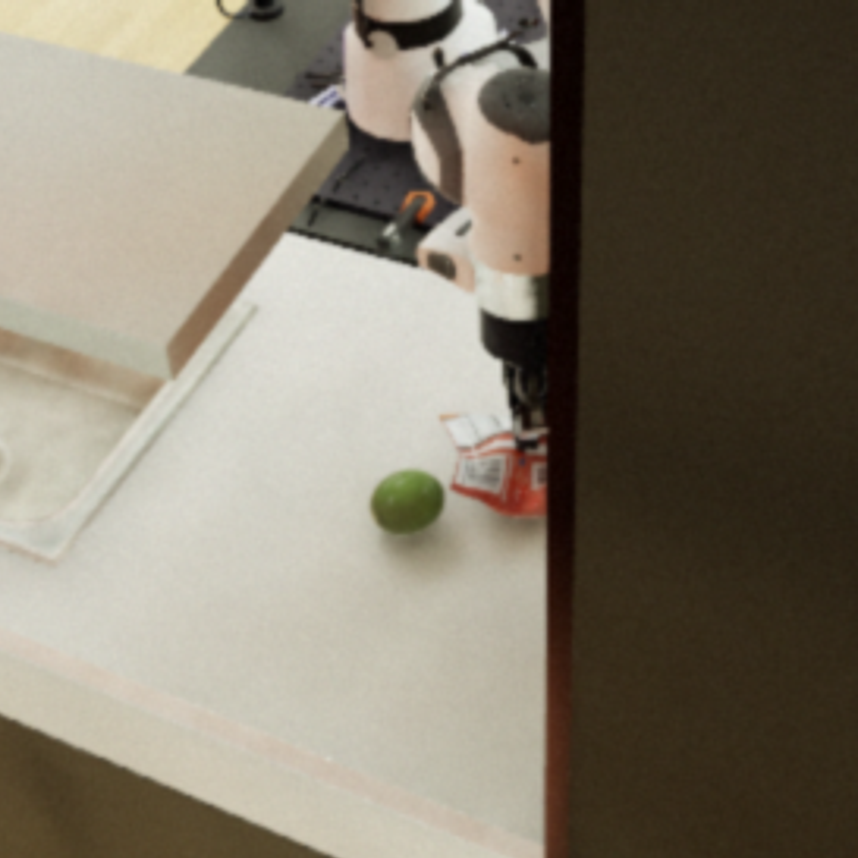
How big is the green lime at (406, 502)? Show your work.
Real size ~ 6.3 cm
Endpoints: (380, 529), (433, 476)
Apparent size = sqrt((433 - 380)**2 + (529 - 476)**2) = 75 px
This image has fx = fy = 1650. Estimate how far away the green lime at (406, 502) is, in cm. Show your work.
Distance = focal length * real size / apparent size = 1650 * 6.3 / 75 = 138.6 cm
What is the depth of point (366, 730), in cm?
129.1
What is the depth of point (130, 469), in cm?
150.6
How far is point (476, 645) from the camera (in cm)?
133.8
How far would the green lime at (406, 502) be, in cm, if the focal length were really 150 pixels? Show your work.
Distance = focal length * real size / apparent size = 150 * 6.3 / 75 = 12.6 cm
